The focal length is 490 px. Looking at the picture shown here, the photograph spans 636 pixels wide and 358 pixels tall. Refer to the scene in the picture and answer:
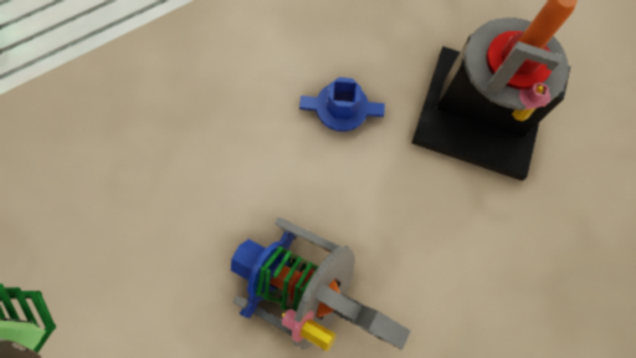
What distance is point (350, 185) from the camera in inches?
13.62

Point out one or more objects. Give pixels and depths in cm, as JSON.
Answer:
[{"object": "spring", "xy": [276, 274], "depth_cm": 28.3}, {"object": "jig", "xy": [444, 127], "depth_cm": 35.4}, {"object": "blue flanged collar", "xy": [353, 106], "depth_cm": 33.7}]

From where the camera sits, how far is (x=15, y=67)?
0.515 m

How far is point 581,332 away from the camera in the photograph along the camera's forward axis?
31.9cm

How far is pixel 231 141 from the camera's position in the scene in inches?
13.93

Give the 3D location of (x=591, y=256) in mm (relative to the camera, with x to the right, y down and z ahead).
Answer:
(188, 53, 335)

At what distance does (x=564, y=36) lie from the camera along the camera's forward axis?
39.4 centimetres

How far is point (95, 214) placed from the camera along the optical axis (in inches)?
13.09

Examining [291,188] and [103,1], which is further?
[103,1]

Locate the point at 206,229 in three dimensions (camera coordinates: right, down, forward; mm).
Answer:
(-76, 34, 332)

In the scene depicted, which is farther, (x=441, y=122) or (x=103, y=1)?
(x=103, y=1)

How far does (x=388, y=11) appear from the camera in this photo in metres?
0.396

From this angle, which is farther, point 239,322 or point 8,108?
point 8,108

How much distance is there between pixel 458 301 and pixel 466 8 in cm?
23.6

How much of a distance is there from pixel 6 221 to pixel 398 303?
0.268 m

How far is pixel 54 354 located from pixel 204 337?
0.092 m

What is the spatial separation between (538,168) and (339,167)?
0.145 metres

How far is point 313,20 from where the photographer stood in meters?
0.390
